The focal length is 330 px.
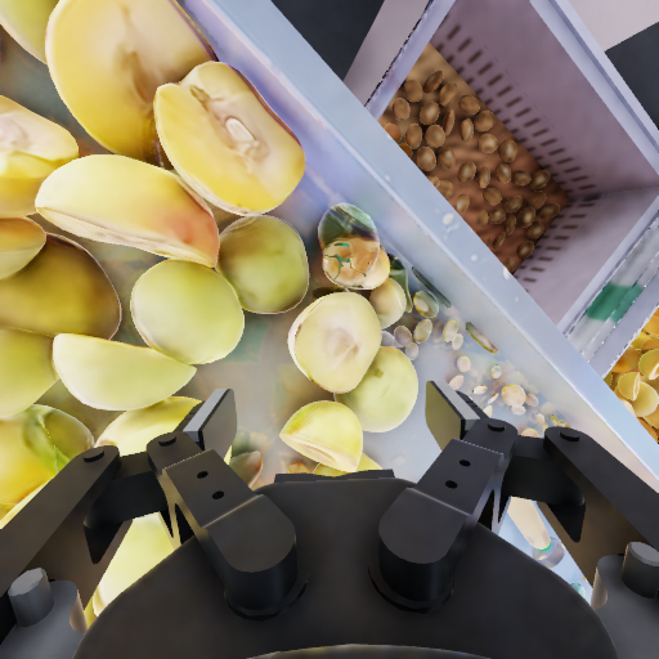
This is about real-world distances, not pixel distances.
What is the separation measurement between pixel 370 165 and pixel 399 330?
0.106 meters

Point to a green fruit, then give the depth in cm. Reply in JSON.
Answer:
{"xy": [272, 281], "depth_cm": 16.8}

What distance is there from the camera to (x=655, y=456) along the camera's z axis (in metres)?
0.228

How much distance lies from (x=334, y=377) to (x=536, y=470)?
10.7 cm

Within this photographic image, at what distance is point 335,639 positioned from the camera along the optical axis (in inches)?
1.89

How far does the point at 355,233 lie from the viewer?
0.617ft

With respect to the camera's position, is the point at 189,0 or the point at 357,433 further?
the point at 357,433

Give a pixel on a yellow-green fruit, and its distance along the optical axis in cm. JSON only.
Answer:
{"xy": [167, 303], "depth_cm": 15.5}

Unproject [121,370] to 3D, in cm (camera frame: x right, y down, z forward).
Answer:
(-9.4, 1.8, 14.7)

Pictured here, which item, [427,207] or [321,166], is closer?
[427,207]

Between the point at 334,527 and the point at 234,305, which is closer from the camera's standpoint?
the point at 334,527

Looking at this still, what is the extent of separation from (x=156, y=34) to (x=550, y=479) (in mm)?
207

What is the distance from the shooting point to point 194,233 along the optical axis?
13.7cm

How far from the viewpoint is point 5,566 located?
0.198 ft

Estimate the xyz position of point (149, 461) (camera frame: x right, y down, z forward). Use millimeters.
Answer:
(-52, 38, 94)

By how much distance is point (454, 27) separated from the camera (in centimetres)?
36.1

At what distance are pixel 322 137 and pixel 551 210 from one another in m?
0.473

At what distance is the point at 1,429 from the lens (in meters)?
0.162

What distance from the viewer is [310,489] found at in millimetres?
78
